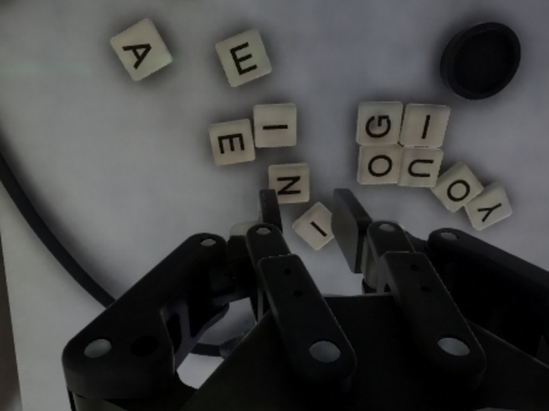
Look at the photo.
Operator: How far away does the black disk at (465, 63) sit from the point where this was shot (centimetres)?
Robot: Around 16.3 centimetres.
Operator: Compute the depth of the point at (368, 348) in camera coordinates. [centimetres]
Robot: Roughly 8.4 centimetres.
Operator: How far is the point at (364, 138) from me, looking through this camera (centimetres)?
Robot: 17.1 centimetres.
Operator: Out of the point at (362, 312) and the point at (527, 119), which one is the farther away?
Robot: Farther: the point at (527, 119)
